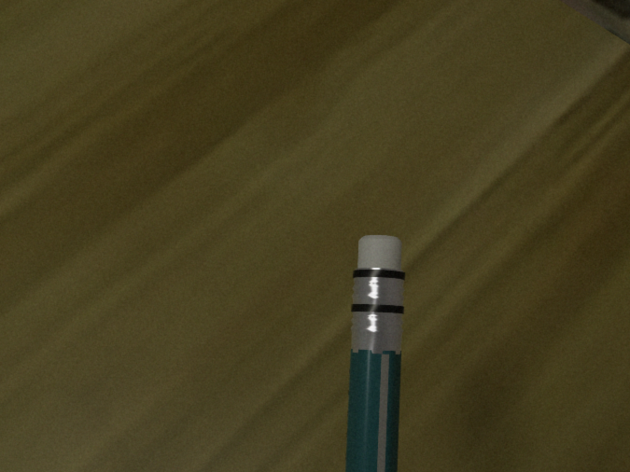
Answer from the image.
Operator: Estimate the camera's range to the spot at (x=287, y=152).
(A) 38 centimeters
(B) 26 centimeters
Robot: B
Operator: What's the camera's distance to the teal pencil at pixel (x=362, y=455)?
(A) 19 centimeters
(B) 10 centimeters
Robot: B
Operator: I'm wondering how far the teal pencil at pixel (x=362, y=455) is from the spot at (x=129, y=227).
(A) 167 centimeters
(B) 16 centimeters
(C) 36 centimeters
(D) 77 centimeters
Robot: B
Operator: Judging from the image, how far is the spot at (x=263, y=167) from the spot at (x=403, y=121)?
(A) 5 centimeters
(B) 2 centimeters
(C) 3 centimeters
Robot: A
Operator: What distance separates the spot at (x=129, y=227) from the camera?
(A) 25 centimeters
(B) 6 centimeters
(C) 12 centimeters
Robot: A
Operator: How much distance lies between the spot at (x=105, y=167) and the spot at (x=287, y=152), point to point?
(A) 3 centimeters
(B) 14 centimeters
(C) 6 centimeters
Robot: C
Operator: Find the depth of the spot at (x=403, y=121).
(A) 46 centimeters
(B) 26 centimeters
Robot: B
